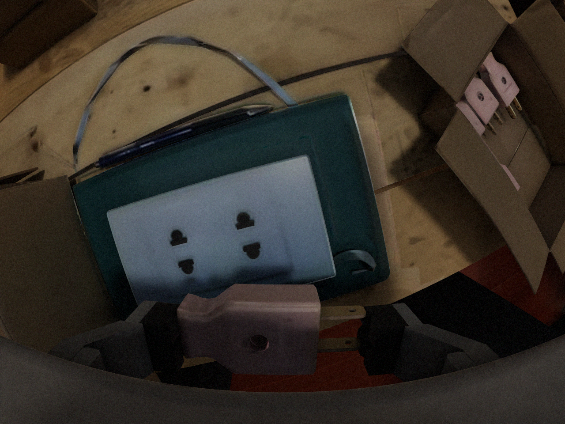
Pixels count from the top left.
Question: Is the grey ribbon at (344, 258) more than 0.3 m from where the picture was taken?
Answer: no

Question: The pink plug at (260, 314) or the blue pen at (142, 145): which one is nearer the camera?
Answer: the pink plug

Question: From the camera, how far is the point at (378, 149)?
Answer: about 0.196 m

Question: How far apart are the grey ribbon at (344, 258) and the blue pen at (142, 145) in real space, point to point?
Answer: about 0.155 m

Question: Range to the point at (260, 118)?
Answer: about 0.176 m

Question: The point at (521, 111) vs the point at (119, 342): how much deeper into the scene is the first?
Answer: about 0.130 m

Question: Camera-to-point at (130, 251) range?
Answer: about 0.146 m

